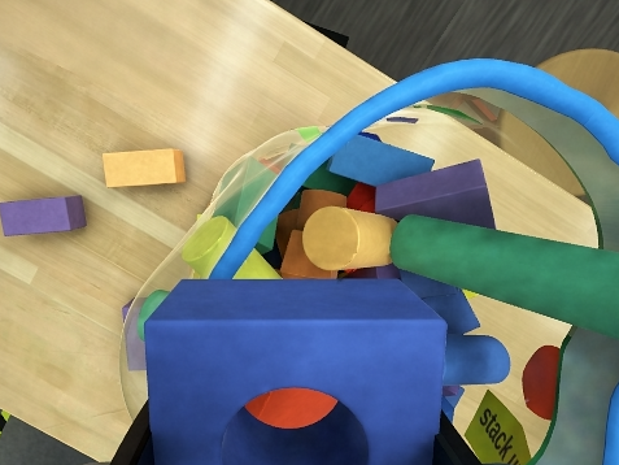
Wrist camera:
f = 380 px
Seen from the camera, the point at 99,143 lies at a depth of 16in.
From where the picture was taken, the long green rod block near 485,259 is about 8in away.
The range from the camera to the blue block near 306,340 is 4in.
The yellow-orange cylinder block near 353,248 and the long green rod block near 485,259 sit about 3in from each other.
The yellow-orange cylinder block near 353,248 has a depth from the camera of 9in.
Seen from the camera, the orange block near 170,169 lies at a depth of 15in.
The point at 260,307 lies at roughly 4in from the camera.
The point at 409,424 lies at roughly 4in from the camera.
